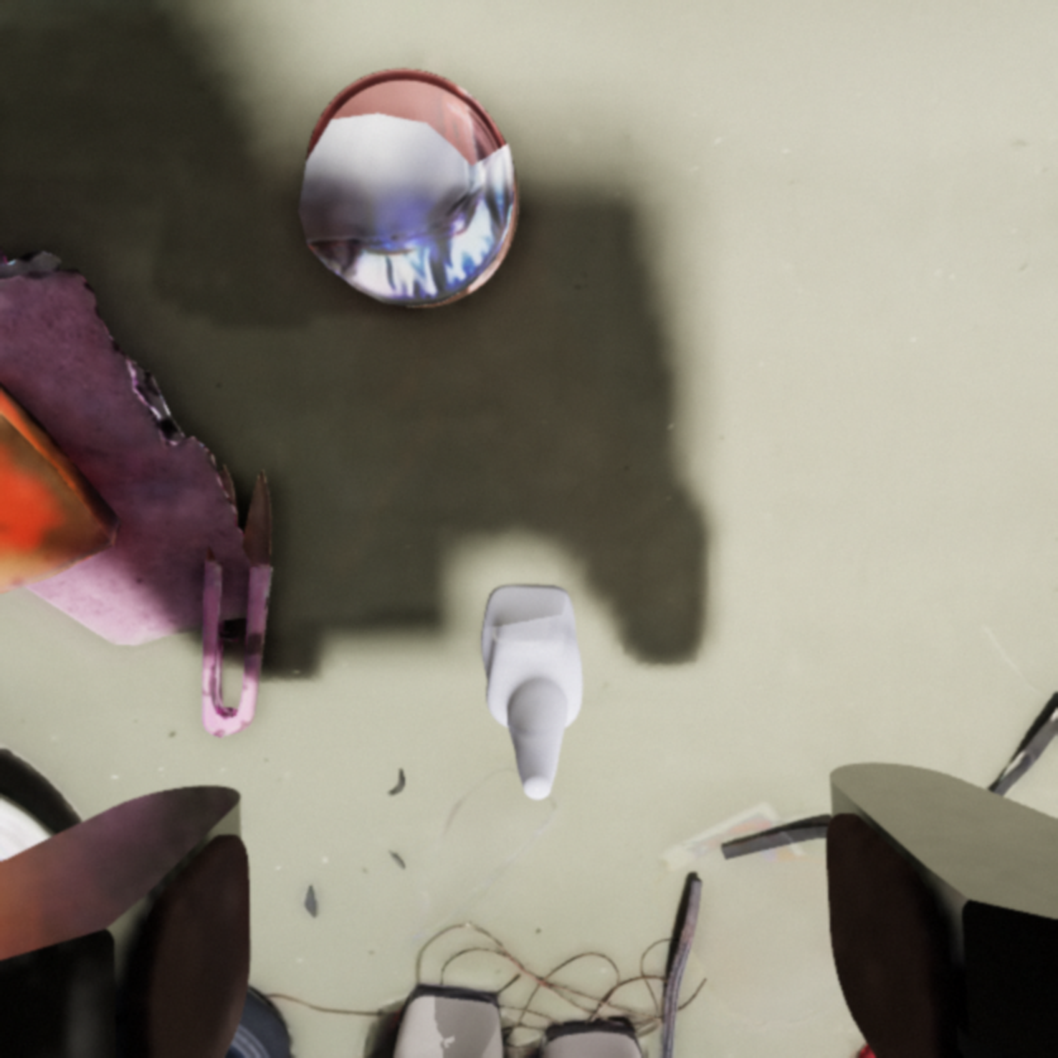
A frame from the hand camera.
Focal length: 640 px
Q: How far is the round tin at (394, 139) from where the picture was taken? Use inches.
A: 7.1in
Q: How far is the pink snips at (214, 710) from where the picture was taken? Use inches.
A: 9.2in
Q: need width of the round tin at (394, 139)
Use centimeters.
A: 6.1cm
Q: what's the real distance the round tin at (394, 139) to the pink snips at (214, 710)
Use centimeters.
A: 19.9cm
